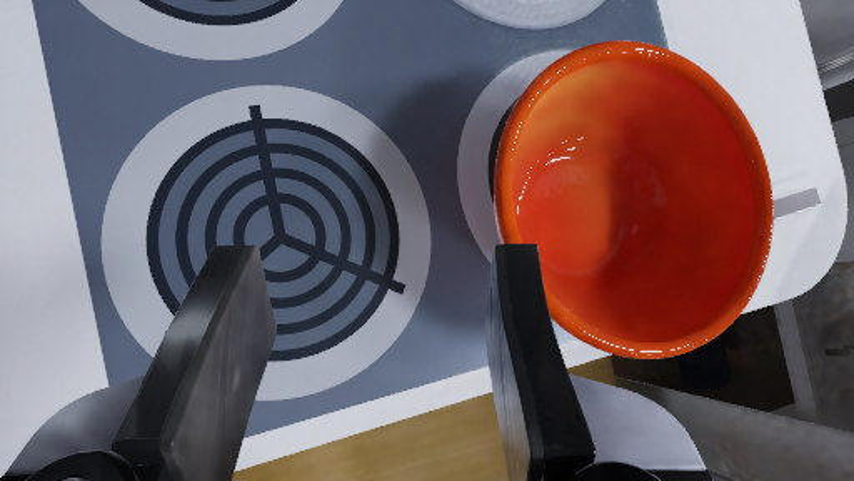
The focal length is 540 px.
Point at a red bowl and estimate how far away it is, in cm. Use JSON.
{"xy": [591, 131], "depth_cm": 23.0}
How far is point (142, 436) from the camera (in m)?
0.06
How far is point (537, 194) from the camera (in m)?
0.23
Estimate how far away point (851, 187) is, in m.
0.55
